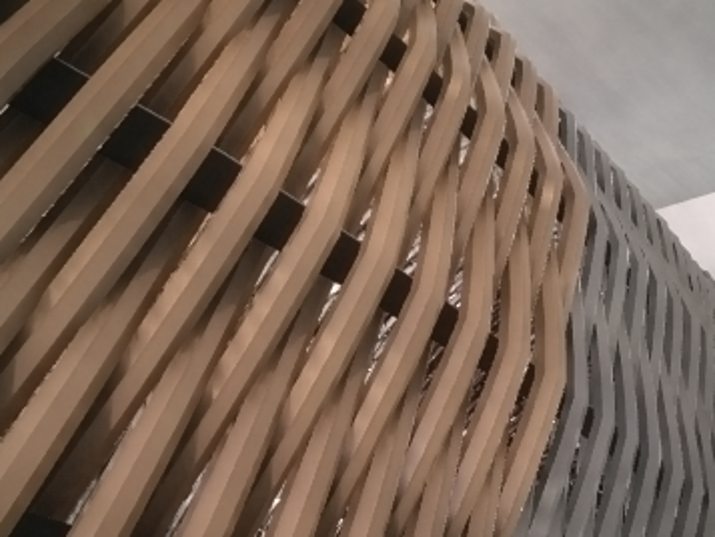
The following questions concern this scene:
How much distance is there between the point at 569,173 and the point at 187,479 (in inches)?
3.88

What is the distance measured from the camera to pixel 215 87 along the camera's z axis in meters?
0.086

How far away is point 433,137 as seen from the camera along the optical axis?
112 millimetres

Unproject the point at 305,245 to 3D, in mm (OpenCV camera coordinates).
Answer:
(-6, -3, 86)

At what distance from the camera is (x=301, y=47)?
0.324ft

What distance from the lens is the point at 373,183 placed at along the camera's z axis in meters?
0.102

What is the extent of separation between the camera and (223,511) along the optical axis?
7.5cm

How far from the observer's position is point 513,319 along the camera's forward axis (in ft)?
0.351

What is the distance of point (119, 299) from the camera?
0.250 ft

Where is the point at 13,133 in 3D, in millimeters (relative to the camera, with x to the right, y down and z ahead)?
(-36, -14, 76)

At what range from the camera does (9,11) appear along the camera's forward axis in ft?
0.262

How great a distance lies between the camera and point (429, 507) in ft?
0.300

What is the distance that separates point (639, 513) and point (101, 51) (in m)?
0.110

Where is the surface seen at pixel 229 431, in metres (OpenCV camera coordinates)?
(-0.014, 0.018, 0.080)
